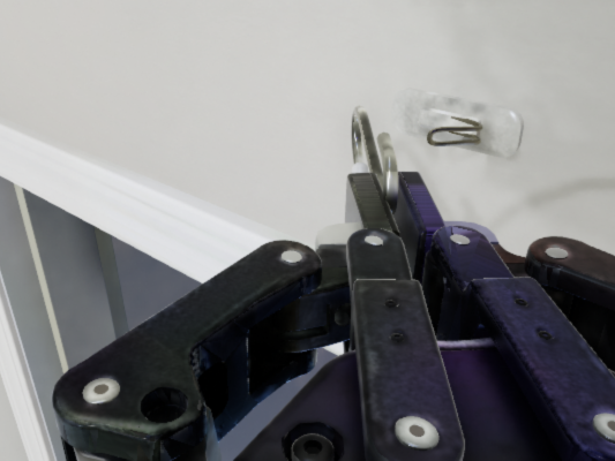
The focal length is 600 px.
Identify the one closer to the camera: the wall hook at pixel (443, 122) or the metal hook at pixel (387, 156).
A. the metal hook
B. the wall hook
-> A. the metal hook
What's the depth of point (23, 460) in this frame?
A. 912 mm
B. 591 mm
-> A. 912 mm
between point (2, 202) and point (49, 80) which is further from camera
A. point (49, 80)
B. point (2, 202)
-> B. point (2, 202)
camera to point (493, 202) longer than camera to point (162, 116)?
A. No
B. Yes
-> A. No
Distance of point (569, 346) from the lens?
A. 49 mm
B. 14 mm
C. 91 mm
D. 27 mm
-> C. 91 mm
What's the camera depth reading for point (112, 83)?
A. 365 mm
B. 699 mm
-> A. 365 mm
